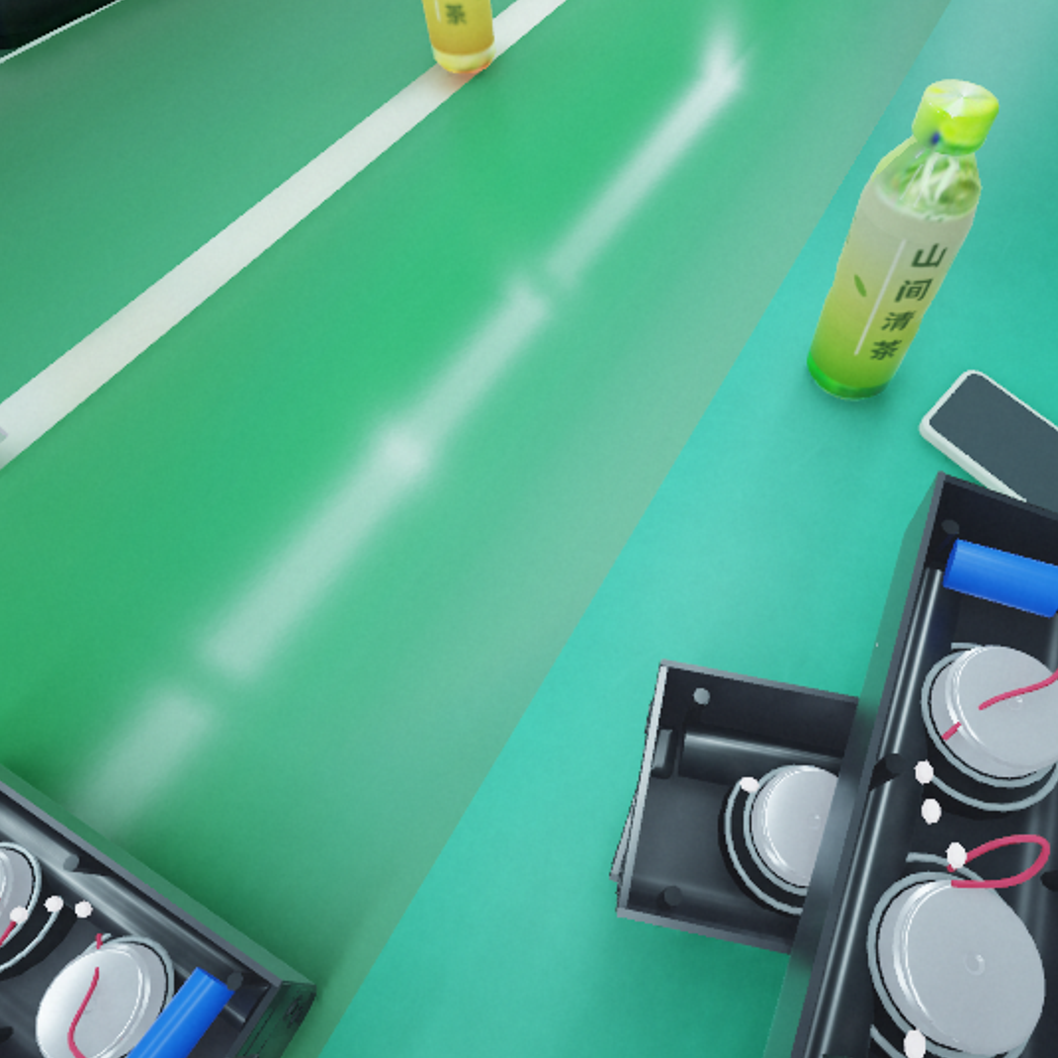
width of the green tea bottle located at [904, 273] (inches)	2.5
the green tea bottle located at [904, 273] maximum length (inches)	7.8
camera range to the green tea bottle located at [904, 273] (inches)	16.4
